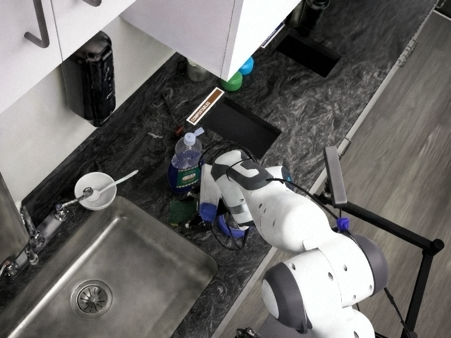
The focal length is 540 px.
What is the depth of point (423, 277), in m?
1.395
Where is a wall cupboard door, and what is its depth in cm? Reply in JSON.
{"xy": [261, 14], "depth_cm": 123.2}
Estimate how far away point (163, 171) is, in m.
1.671
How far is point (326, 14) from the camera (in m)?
2.130
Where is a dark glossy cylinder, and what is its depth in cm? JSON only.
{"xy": [316, 6], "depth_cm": 190.0}
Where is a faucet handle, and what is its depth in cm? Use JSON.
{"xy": [87, 190], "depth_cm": 148.6}
